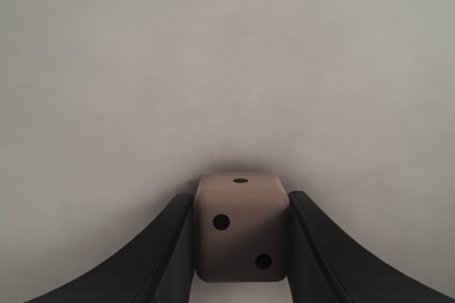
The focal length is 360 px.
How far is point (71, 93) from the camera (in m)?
0.134
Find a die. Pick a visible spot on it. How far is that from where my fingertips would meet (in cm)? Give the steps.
Where the fingertips would meet: at (241, 218), depth ≈ 12.3 cm
Die: at (256, 244), depth ≈ 11.0 cm
Ahead = object depth - fingertip depth = 11.0 - 12.3 = -1.3 cm
Right of the fingertips ≈ 0.4 cm
Down from the fingertips ≈ 0.4 cm
Distance = sqrt(ahead^2 + right^2 + down^2) = sqrt((-1.3)^2 + 0.4^2 + 0.4^2) = 1.4 cm
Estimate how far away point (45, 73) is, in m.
0.133
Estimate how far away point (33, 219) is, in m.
0.141
